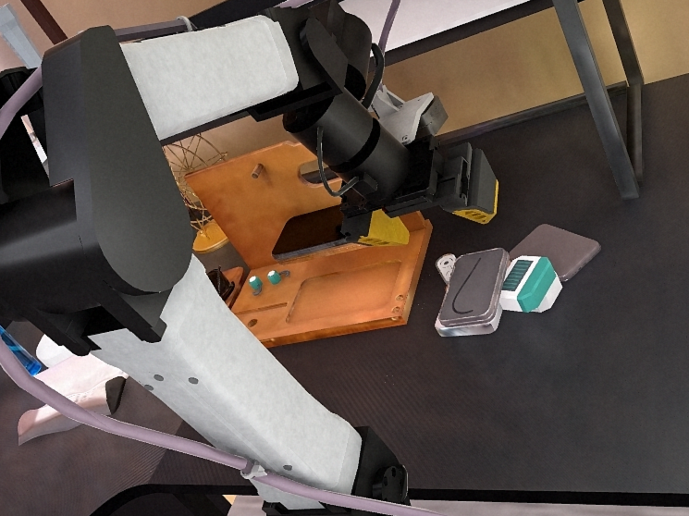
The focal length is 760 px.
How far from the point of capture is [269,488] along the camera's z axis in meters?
0.477

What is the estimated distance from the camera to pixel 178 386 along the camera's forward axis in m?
0.401

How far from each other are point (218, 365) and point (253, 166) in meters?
0.567

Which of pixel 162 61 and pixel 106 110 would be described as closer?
pixel 106 110

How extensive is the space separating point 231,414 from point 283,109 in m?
0.262

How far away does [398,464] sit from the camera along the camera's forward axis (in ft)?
1.751

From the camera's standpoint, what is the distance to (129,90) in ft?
1.175

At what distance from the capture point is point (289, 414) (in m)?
0.452

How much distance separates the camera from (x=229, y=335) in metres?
0.418

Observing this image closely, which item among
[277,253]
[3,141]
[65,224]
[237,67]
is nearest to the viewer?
[65,224]

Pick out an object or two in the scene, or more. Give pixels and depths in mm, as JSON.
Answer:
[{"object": "grey rectangular case", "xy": [469, 301], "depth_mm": 743}, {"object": "white teal block", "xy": [525, 274], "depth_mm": 740}, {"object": "black phone", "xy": [313, 232], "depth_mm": 925}, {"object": "gold wheel ornament", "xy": [214, 233], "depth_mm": 1237}]

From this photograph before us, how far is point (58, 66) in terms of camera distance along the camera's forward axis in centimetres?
34.2

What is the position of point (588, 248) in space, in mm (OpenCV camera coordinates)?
(252, -10, 781)

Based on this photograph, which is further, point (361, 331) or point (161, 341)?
point (361, 331)

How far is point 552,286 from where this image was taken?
0.749 metres

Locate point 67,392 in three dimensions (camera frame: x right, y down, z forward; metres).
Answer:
(-0.390, 0.190, 1.069)

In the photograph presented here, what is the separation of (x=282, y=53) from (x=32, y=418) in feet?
2.481

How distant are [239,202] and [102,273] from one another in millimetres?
666
